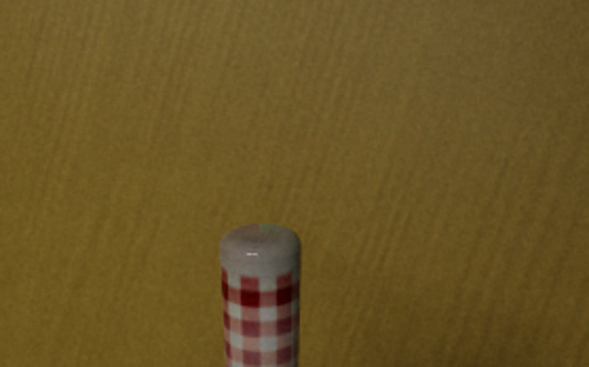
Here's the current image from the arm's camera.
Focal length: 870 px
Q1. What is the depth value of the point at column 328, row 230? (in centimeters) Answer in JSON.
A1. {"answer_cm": 28.9}

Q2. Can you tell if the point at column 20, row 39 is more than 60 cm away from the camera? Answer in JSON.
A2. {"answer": false}

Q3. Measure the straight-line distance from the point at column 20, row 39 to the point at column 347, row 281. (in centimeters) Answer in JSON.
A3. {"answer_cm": 14.2}

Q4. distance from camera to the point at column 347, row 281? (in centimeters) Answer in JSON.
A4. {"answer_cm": 28.9}

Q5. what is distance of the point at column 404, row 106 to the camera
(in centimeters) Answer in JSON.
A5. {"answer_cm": 28.3}

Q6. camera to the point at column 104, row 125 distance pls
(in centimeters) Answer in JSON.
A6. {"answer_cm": 30.0}

